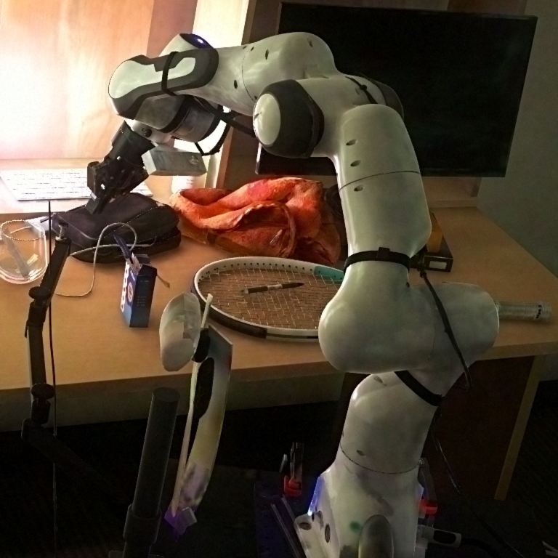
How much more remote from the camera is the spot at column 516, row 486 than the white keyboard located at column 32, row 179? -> Around 0.81 meters
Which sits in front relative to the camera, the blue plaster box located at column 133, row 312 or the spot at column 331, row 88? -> The spot at column 331, row 88
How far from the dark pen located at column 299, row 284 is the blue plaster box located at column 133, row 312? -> Around 0.36 meters
